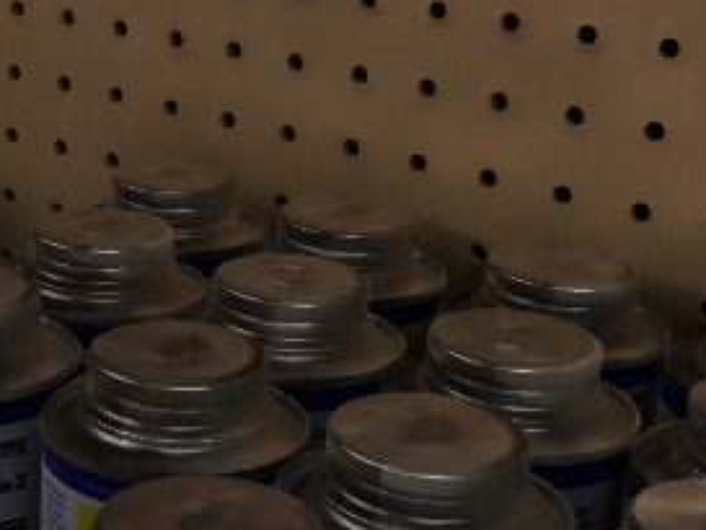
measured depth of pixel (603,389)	40.1 centimeters
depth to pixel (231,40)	54.1 centimeters
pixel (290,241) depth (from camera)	48.0 centimeters
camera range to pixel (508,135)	49.8 centimeters
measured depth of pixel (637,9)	46.9 centimeters
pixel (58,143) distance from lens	59.3 centimeters
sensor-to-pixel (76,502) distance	35.1 centimeters
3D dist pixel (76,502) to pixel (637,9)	23.2 centimeters
